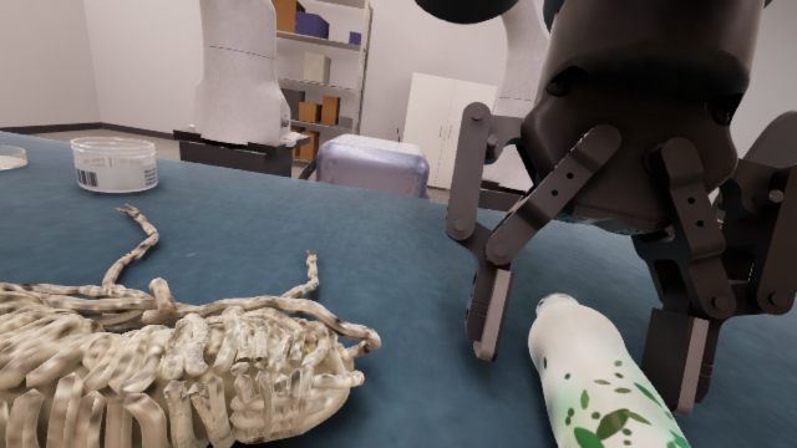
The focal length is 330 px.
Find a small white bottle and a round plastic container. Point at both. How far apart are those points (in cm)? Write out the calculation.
Small white bottle: pixel (570, 360), depth ≈ 12.0 cm
Round plastic container: pixel (113, 164), depth ≈ 27.2 cm
Difference in the image plane ≈ 31.5 cm
Depth difference = 27.2 - 12.0 = 15.2 cm
Distance = √(difference in the image plane² + depth difference²) = √(31.5² + 15.2²) = 35.0 cm
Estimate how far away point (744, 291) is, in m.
0.126
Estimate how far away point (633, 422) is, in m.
0.092
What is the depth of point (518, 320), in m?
0.196
